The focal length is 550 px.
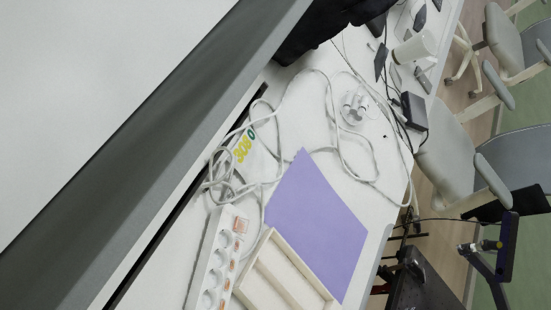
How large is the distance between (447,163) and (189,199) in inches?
72.46

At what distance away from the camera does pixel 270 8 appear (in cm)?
101.7

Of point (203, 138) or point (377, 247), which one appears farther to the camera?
point (377, 247)

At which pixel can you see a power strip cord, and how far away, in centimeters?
[234,193], 118.0 centimeters

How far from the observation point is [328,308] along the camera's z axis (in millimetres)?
1305

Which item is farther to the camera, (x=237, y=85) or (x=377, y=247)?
(x=377, y=247)

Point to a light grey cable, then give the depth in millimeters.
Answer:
(341, 156), 1547 millimeters

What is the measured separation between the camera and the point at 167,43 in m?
1.209

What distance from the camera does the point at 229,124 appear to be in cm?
127.2

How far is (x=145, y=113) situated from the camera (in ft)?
3.327

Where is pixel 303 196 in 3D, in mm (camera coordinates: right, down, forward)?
(71, 105, 1386)

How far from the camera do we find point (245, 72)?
753 mm

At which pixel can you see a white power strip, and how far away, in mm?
(219, 280), 1079 mm

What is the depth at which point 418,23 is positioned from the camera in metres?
2.170

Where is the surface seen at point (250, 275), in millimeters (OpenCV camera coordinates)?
(-53, 256, 1184)

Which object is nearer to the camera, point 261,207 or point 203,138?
point 203,138

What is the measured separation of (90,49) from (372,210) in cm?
90.3

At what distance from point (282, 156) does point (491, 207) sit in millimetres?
1626

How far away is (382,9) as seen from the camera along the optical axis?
4.147ft

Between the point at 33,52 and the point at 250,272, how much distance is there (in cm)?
60.5
